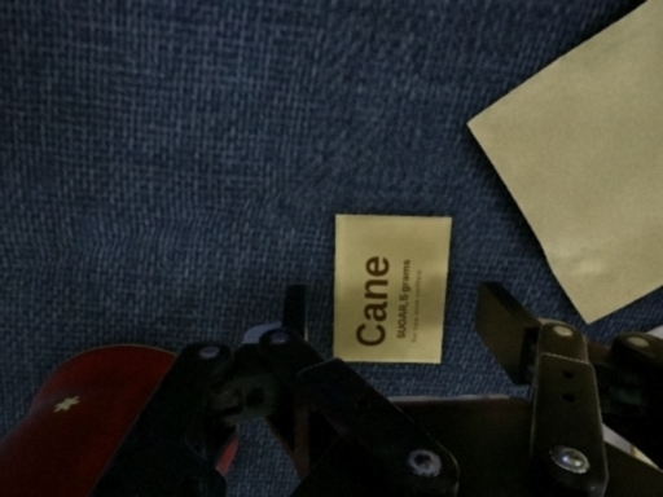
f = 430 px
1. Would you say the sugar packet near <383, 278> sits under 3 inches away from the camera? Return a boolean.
False
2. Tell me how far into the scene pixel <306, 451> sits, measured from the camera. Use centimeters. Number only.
10.3
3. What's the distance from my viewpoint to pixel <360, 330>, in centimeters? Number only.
18.5
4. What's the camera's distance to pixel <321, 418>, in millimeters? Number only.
101
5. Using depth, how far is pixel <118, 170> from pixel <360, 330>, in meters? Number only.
0.115
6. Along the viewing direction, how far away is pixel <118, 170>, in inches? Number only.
6.4
